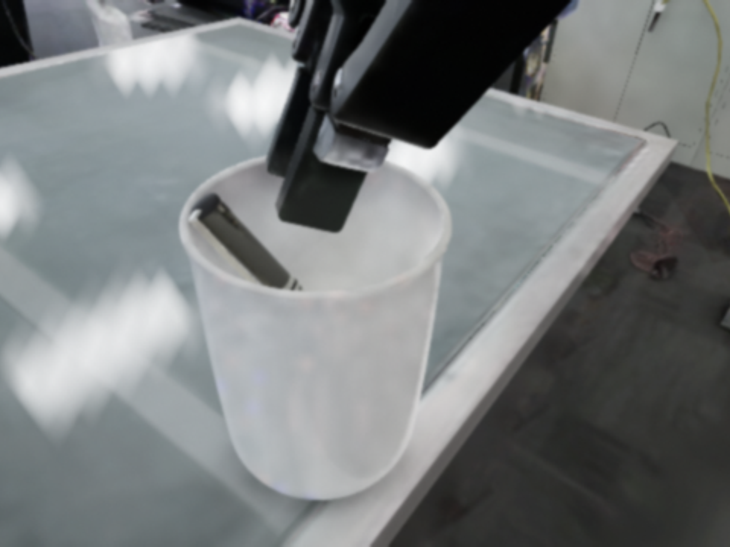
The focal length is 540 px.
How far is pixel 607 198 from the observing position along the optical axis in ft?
1.47

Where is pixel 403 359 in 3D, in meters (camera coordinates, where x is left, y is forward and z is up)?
(-0.013, 0.181, -0.029)

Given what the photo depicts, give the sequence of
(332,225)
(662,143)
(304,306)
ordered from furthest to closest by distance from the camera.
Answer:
(662,143)
(332,225)
(304,306)

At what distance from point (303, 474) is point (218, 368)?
0.175 feet

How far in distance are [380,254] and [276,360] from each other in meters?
0.08

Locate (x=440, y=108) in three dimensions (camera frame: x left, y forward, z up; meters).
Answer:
(-0.017, 0.123, 0.037)

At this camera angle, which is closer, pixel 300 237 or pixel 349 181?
pixel 349 181

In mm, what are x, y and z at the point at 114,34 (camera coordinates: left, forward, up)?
(835, 1838, 799)

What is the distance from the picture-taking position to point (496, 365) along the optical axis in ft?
0.97

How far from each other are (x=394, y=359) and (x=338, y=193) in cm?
5.6

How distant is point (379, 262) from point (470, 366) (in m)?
0.10

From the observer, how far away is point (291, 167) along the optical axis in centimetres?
16.3

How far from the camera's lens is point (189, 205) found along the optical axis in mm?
180

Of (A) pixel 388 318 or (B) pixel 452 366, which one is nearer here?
(A) pixel 388 318

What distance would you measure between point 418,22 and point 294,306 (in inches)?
3.14

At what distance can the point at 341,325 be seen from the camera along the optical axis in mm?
157

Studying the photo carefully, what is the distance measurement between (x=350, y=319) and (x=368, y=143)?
0.163ft

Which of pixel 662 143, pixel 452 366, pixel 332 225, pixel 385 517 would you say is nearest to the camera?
pixel 332 225

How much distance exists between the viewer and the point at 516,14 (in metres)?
0.10

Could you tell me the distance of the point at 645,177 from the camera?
482mm

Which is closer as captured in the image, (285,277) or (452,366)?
(285,277)

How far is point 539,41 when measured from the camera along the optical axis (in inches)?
68.46

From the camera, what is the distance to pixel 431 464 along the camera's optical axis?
0.25 m
